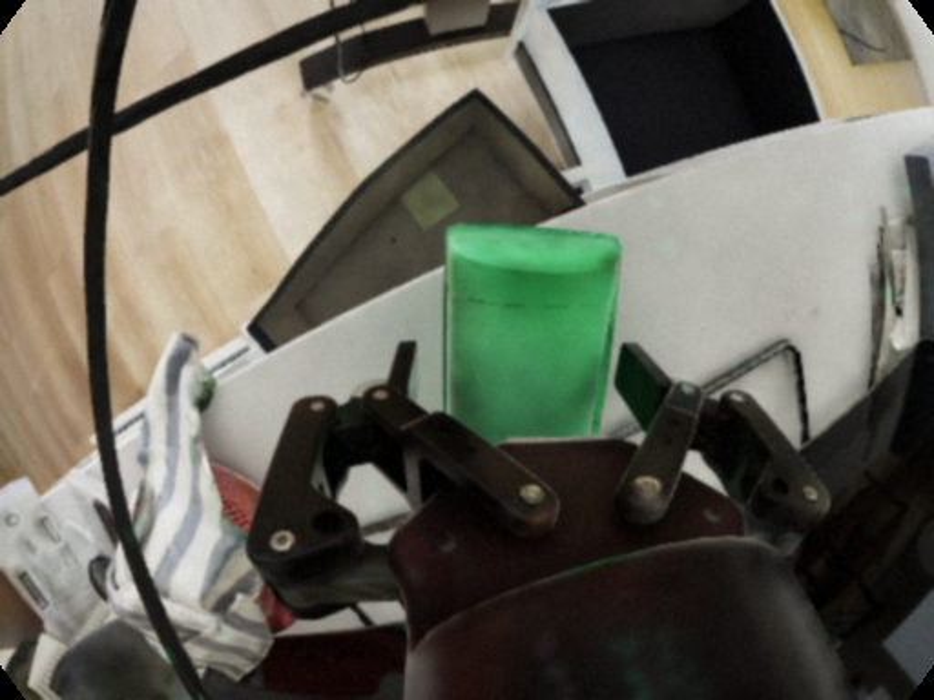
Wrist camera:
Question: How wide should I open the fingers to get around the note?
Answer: 4.7 centimetres

